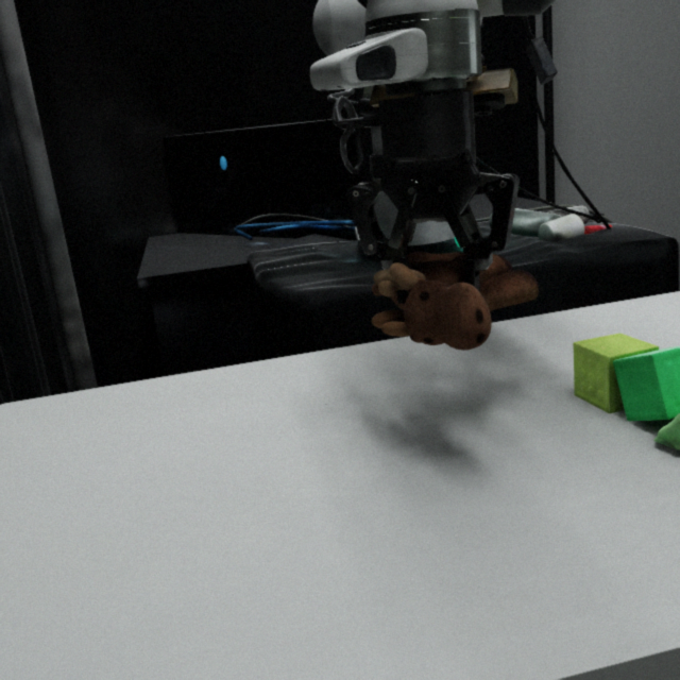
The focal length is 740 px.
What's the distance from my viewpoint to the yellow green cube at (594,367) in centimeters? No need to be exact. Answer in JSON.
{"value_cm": 68}
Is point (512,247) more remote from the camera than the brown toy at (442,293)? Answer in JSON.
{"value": true}
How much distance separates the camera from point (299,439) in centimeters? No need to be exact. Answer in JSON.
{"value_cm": 69}
